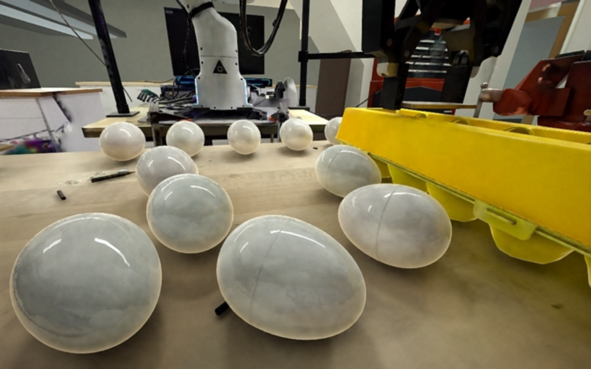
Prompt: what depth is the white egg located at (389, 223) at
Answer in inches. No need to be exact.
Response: The camera is separated from the white egg located at (389, 223) by 5in.

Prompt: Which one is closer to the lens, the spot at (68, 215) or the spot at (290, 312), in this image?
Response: Looking at the spot at (68, 215) and the spot at (290, 312), what sits nearer the lens is the spot at (290, 312).

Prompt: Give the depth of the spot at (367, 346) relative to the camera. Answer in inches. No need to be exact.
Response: The distance from the camera to the spot at (367, 346) is 4in.

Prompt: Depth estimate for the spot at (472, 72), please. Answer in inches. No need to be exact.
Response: The spot at (472, 72) has a depth from the camera of 9in.

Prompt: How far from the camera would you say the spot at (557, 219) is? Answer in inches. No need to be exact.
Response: The distance between the lens and the spot at (557, 219) is 4in.

